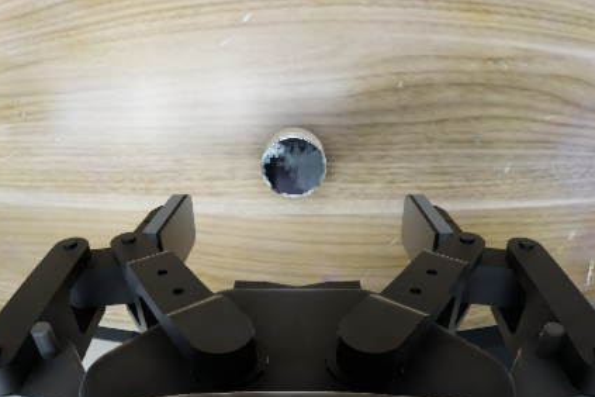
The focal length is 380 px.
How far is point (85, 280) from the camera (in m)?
0.096
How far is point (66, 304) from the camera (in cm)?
8.0
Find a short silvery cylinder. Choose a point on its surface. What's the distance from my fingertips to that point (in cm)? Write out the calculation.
Where the fingertips would meet: pixel (298, 211), depth ≈ 15.6 cm
Short silvery cylinder: pixel (293, 165), depth ≈ 20.3 cm
Forward = object depth - fingertip depth = 20.3 - 15.6 = 4.7 cm
Right of the fingertips ≈ -0.3 cm
Down from the fingertips ≈ -1.8 cm
Distance = sqrt(forward^2 + right^2 + down^2) = sqrt(4.7^2 + (-0.3)^2 + (-1.8)^2) = 5.0 cm
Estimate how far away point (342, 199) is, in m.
0.229
